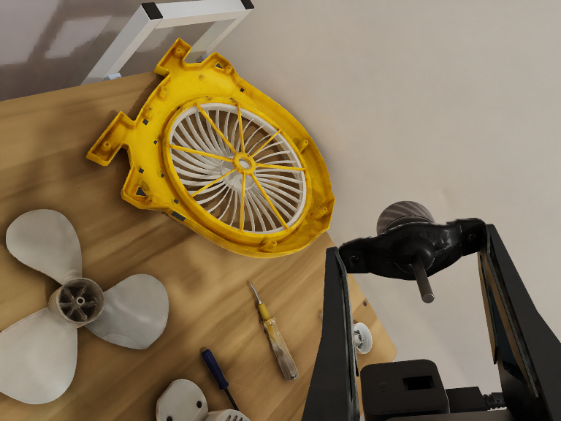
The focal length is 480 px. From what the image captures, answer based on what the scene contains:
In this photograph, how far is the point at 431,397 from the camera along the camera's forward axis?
0.235 meters

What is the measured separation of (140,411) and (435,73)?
44.7cm

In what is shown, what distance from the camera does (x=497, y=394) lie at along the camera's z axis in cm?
24.5

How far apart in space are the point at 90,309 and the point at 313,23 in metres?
0.408

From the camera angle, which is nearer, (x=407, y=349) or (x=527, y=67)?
(x=527, y=67)

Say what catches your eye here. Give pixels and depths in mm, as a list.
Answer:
- blue screwdriver (215, 373): 455 mm
- rotor (410, 249): 176 mm
- white fan blade (23, 371): 344 mm

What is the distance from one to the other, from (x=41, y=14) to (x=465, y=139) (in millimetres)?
569

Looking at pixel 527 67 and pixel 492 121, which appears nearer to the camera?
pixel 527 67

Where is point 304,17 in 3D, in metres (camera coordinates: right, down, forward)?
(0.029, -0.234, 0.578)

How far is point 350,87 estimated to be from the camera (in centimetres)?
58.1

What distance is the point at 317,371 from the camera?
0.544 ft

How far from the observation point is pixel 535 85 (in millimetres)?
475

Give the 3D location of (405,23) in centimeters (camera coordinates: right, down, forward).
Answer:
(13.6, -20.4, 51.9)

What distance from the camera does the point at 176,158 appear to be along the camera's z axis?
0.519 meters

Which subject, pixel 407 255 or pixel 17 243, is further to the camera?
pixel 17 243

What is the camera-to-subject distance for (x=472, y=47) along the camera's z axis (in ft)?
1.614

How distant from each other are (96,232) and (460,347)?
0.488m

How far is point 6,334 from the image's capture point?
1.156 feet
